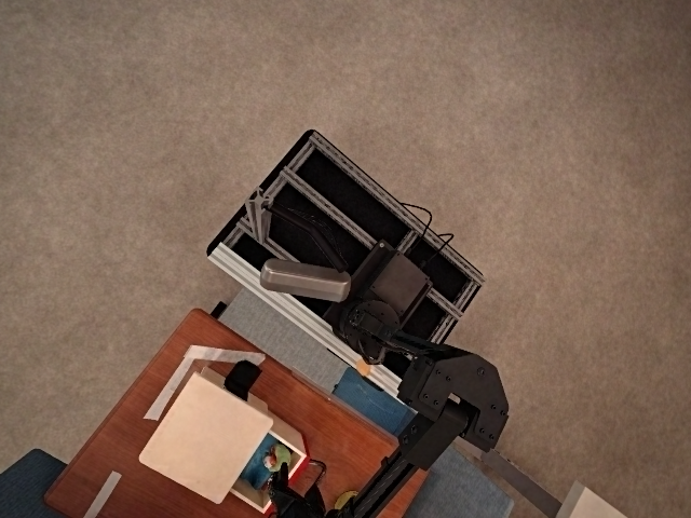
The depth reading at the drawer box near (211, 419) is 55.6 cm.
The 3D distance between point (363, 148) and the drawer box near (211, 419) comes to 115.6 cm.
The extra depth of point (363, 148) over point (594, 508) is 66.9 cm.
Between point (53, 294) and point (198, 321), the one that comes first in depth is point (198, 321).
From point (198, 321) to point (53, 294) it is 86.7 cm.
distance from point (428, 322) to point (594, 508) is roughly 53.1 cm
